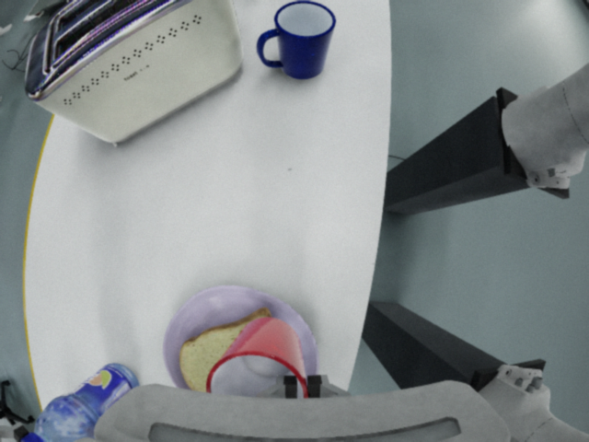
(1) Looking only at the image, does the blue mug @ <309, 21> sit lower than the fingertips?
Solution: no
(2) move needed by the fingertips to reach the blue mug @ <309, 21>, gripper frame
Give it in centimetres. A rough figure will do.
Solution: 2 cm to the right / 40 cm up / 8 cm forward
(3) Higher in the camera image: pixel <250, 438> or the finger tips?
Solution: the finger tips
